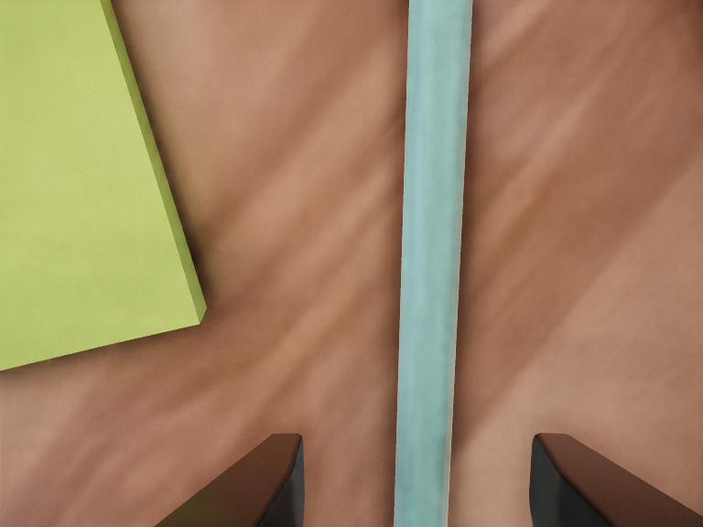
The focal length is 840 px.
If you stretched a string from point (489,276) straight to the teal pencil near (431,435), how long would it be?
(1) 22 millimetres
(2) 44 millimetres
1
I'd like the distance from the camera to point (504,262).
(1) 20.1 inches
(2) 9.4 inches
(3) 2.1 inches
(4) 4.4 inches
4
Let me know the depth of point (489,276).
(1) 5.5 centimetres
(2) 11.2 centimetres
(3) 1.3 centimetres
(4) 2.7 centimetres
2
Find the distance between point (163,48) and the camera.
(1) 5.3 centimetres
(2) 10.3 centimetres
2
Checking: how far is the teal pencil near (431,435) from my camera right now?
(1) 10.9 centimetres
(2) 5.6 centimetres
1
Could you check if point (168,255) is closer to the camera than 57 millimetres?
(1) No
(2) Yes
1
